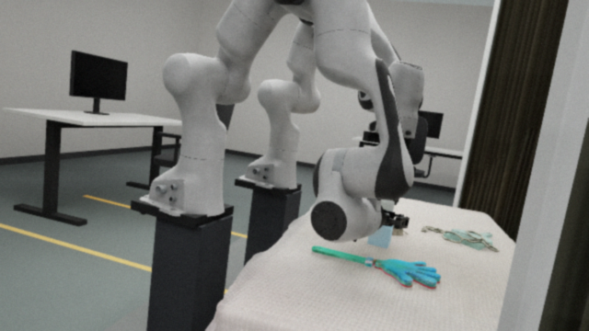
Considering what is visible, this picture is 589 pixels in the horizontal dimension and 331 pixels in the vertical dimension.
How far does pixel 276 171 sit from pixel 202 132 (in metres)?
0.501

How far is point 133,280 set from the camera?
2.043 meters

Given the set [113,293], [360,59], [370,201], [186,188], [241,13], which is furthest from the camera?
[113,293]

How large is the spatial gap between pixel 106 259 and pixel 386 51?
6.490ft

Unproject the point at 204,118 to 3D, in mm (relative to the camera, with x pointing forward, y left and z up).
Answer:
(925, 214, 113)

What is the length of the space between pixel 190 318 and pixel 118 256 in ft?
5.148

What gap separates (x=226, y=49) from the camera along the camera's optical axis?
88.9 centimetres

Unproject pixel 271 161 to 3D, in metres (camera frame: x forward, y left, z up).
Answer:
(1.419, 0.086, 0.015)

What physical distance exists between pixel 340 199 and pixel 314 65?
2.575 feet

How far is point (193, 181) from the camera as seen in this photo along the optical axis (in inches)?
37.30

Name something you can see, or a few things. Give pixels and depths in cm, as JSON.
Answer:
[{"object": "beige twisted cord", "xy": [477, 241], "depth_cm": 106.4}, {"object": "hand clapper", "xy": [405, 268], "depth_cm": 79.6}]

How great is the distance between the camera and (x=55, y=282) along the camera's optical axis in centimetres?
191.9

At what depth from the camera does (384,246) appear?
95.6 centimetres

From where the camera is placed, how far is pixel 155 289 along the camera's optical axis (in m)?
1.008

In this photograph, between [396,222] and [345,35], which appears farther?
[396,222]

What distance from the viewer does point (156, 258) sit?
99.7cm

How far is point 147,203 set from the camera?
986mm

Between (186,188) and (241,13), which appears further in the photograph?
(186,188)
